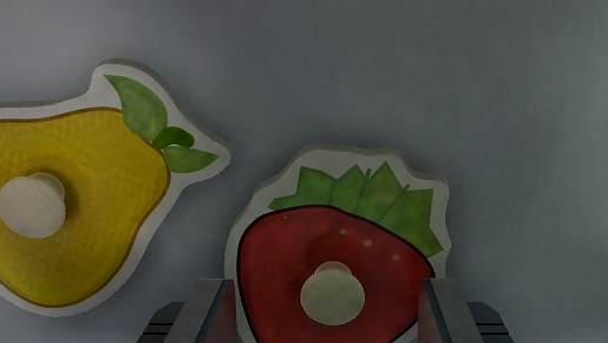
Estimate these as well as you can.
[request] does the gripper need to shift right to line up with point <506, 103>
[reply] Yes.
[request] Determine the left-right offset of point <518, 117> from the fingertips. (in cm) Round it.
[reply] right by 4
[request] In the eye-in-hand camera, how far vertically is point <506, 103> from the gripper's approach line (cm)? Round it.
[reply] up by 4
